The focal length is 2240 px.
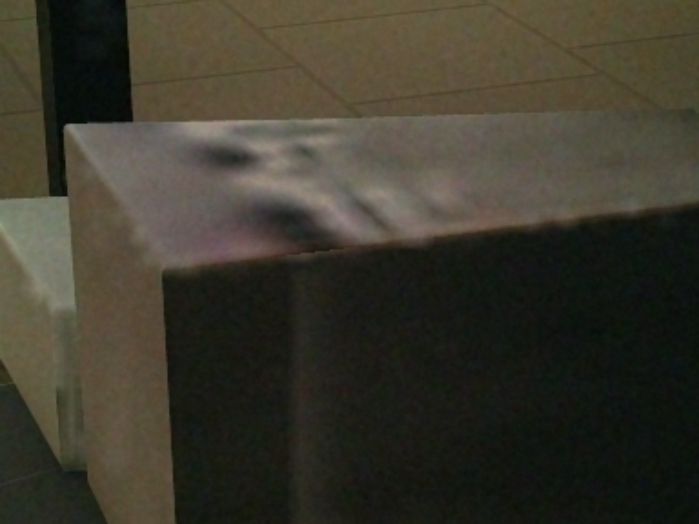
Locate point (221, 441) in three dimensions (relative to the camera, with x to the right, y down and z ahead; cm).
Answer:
(-2.3, 3.2, 39.7)

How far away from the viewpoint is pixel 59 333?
485 millimetres

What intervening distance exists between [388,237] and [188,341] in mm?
40

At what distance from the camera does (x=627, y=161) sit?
1.409 ft

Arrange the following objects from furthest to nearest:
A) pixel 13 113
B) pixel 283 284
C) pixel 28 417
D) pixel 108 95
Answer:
1. pixel 13 113
2. pixel 108 95
3. pixel 28 417
4. pixel 283 284

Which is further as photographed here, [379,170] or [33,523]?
[33,523]

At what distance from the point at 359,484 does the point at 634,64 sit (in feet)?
7.317

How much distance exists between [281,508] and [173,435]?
2.6 cm

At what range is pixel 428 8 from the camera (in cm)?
285.7

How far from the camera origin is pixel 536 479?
0.419 meters

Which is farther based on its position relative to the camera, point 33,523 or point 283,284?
point 33,523

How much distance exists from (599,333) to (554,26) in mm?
2379

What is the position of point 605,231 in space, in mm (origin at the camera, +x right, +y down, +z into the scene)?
(46, -5, 405)

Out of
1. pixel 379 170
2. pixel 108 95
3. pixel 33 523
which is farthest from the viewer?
pixel 108 95

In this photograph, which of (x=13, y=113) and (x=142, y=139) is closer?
(x=142, y=139)

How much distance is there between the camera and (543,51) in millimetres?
2656

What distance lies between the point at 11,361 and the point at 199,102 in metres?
1.965

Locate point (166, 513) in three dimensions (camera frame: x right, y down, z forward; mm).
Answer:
(-33, 46, 407)

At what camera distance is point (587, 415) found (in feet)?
1.368

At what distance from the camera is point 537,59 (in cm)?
262.8

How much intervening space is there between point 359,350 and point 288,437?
2.0cm

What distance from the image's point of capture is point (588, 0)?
2.875 m

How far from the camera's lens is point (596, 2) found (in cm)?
286.5
